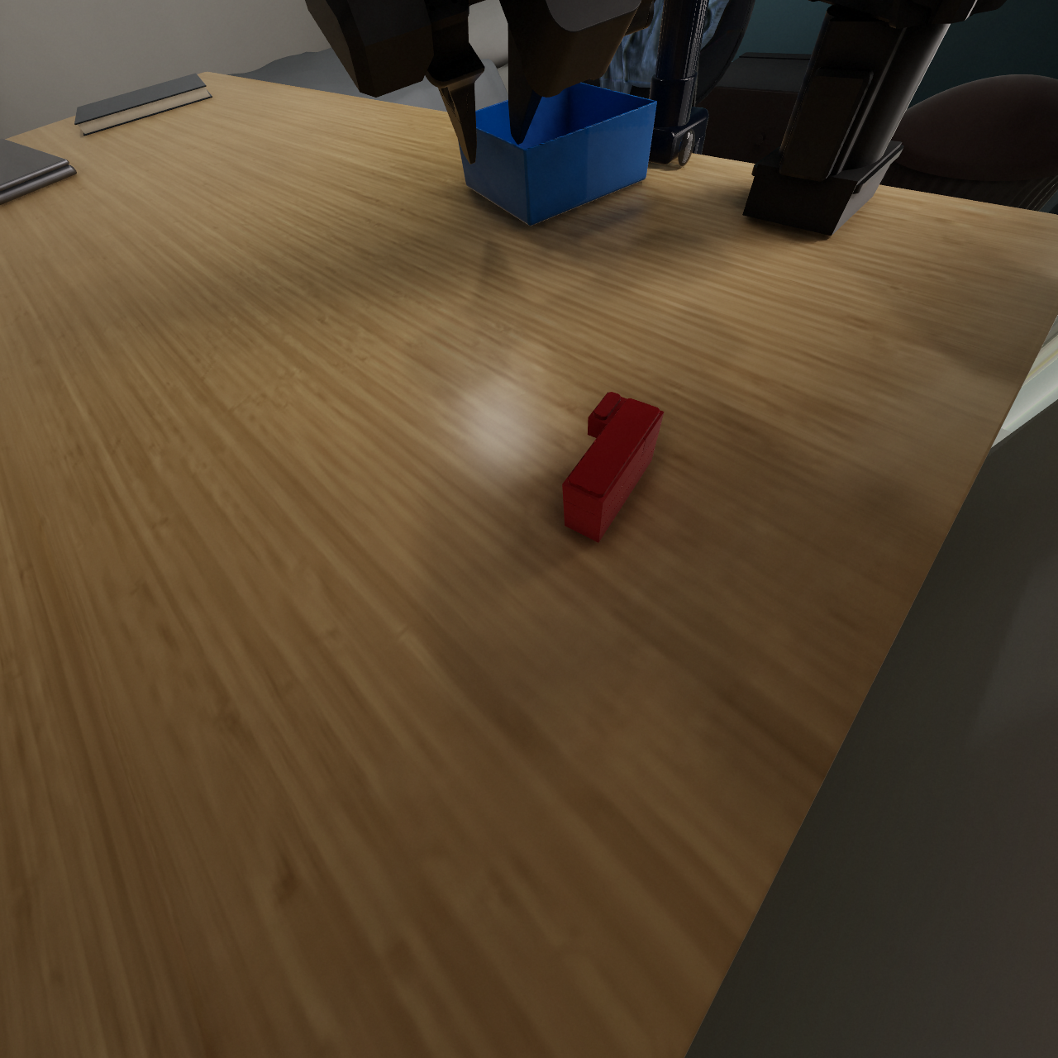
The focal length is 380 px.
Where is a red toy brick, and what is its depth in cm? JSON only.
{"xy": [589, 516], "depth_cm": 13.8}
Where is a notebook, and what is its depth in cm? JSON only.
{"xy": [148, 102], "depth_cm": 62.4}
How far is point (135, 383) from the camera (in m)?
0.245
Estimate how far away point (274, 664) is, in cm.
14.2
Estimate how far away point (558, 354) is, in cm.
21.2
